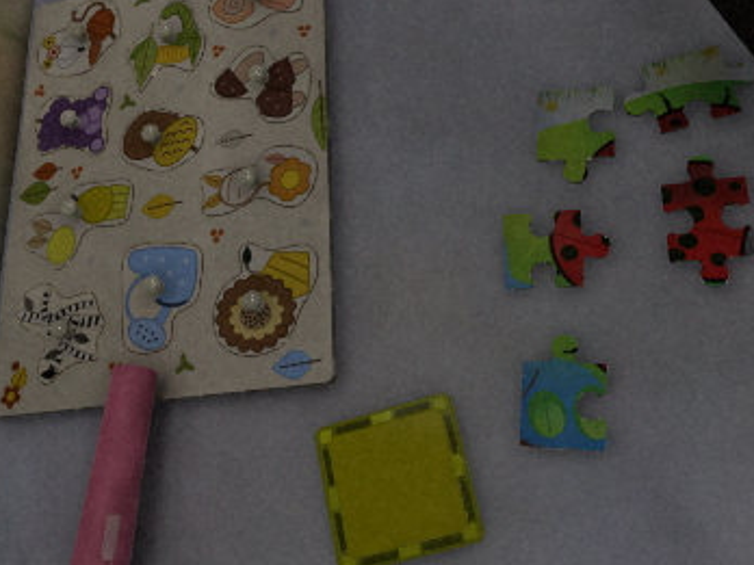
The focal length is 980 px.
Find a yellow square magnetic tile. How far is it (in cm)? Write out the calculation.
Pixel: (423, 496)
Edge pixels: (377, 411), (413, 558)
Apparent size = √((413 − 377)² + (558 − 411)²) = 151 px
True size ≈ 7.3 cm
Depth = focal length × true size ÷ apparent size = 980 × 7.3 ÷ 151 = 47.4 cm
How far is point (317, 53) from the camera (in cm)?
60.4
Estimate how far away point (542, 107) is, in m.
0.544
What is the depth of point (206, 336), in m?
0.555
